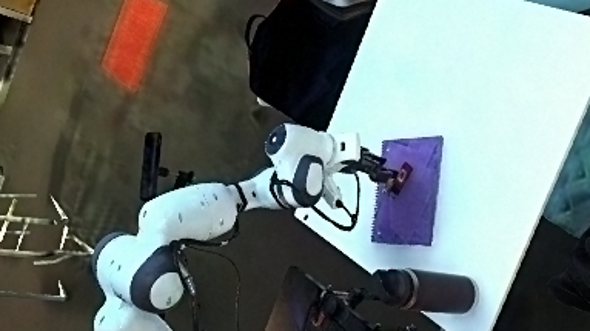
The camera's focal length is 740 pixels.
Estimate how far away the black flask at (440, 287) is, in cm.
153.6
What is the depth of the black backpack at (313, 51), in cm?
206.8
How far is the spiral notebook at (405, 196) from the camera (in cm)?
184.3
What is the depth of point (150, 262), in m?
1.292
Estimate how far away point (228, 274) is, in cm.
359.5
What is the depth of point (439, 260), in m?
1.728
